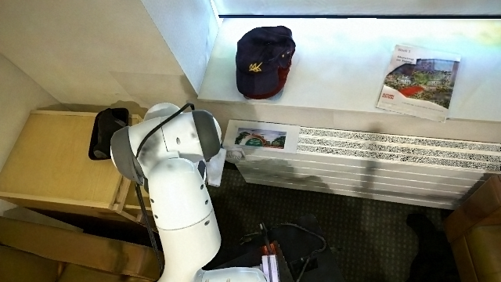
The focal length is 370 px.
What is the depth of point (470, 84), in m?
1.22
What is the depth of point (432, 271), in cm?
167.5
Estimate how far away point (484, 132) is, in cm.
125.4
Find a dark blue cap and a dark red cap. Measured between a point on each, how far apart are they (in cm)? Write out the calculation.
Dark blue cap: at (251, 56), depth ≈ 130.5 cm
Dark red cap: at (284, 74), depth ≈ 134.2 cm
Difference across the image ≈ 13.2 cm
Depth difference = 134.2 - 130.5 = 3.7 cm
Total distance = √(difference across the image² + depth difference²) = √(13.2² + 3.7²) = 13.7 cm
